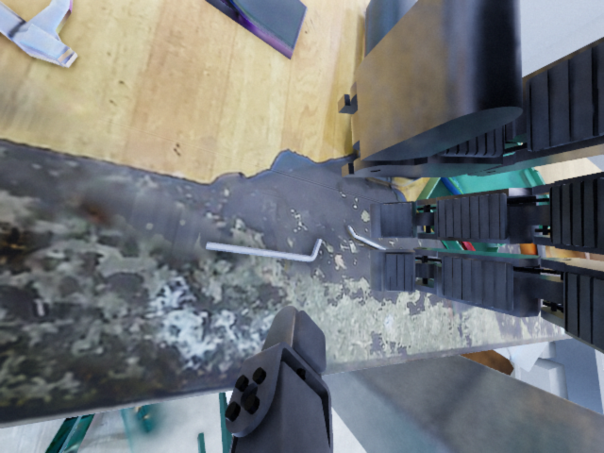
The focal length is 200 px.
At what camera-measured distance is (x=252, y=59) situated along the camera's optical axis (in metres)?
0.179

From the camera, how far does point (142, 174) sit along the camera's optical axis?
136mm

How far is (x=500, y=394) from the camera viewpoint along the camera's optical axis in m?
0.213

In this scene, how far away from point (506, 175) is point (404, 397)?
0.296 m

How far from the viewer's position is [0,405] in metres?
0.100

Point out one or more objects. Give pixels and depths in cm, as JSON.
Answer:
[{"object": "silver caliper", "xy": [47, 44], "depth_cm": 11.8}]

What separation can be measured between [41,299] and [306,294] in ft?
0.528

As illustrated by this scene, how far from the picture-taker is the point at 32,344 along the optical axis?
0.350 feet

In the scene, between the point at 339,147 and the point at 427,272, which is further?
the point at 339,147

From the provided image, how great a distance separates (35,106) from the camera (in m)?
0.118

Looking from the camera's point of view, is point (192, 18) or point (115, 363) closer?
point (115, 363)

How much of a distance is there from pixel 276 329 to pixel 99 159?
0.499ft

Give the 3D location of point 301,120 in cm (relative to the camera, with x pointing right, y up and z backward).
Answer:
(0.0, 10.2, -19.2)

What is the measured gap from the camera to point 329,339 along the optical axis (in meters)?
0.177

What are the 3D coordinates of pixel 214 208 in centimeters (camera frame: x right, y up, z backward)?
(-6.6, 1.4, -15.1)

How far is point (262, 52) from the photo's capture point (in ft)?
0.603

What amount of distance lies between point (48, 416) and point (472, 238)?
238 millimetres
